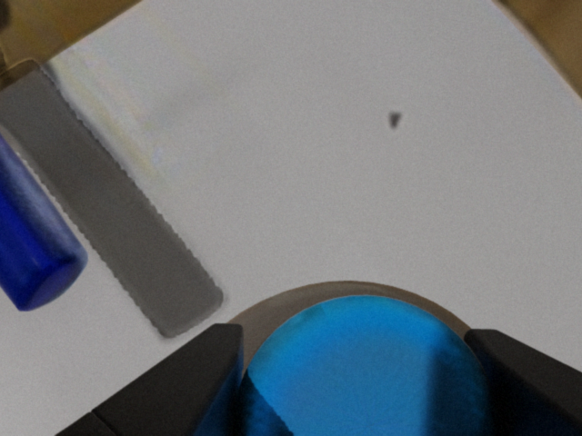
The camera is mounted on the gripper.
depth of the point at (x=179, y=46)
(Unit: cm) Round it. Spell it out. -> thirty-eight centimetres
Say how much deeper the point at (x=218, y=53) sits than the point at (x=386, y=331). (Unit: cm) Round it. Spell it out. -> twenty-eight centimetres
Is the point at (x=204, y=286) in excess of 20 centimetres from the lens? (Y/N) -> Y
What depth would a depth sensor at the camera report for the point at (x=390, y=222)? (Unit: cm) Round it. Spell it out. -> thirty-five centimetres
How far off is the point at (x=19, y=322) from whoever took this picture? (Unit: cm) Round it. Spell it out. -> thirty-four centimetres
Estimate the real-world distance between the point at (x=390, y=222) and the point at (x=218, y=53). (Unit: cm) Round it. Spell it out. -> twelve centimetres
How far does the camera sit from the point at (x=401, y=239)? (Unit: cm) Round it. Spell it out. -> thirty-five centimetres
